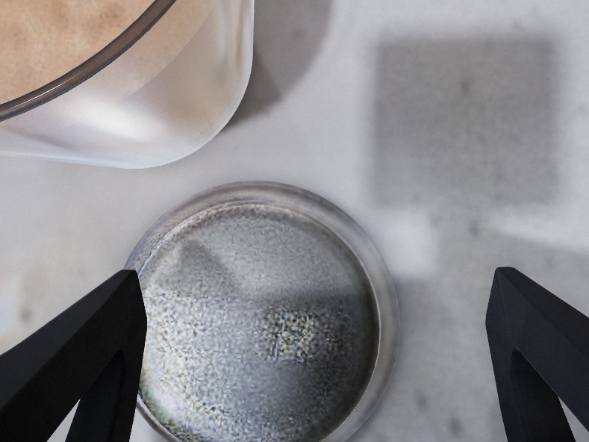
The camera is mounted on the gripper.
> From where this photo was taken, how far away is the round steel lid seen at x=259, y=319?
About 141 millimetres
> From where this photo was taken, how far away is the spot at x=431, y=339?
About 154 millimetres
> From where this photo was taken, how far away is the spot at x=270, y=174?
About 157 millimetres
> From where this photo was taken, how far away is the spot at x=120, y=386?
About 105 millimetres
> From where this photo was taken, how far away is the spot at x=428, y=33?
About 157 millimetres
